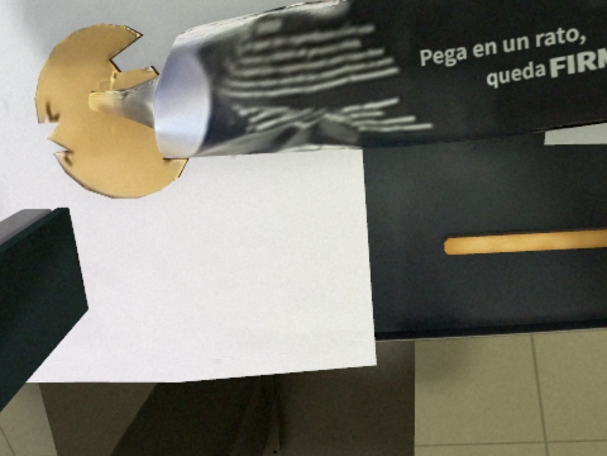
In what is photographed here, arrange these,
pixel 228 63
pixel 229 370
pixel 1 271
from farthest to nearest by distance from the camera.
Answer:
pixel 229 370, pixel 228 63, pixel 1 271

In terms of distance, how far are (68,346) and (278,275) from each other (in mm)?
91

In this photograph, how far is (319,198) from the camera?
17.9 cm

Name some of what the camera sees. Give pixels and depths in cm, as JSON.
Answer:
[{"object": "thin tan wooden stick", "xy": [468, 241], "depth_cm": 17.5}]

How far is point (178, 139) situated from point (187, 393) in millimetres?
613

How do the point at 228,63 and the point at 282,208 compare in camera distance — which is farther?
the point at 282,208

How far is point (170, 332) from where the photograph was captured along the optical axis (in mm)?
205

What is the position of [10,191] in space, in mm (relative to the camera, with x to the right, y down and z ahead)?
(-104, -13, 195)

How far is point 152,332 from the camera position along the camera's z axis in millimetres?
206

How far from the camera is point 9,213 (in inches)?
7.79

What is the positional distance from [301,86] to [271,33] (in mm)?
17

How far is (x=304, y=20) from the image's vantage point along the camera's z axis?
6.02 inches

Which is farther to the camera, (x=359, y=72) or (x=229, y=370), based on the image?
(x=229, y=370)

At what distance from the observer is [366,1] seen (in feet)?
0.501

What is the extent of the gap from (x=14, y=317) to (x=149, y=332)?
5.18 inches

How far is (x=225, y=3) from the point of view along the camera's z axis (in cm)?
16.3

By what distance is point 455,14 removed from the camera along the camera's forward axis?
150mm

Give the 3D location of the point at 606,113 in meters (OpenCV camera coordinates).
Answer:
(0.086, -0.033, 0.151)
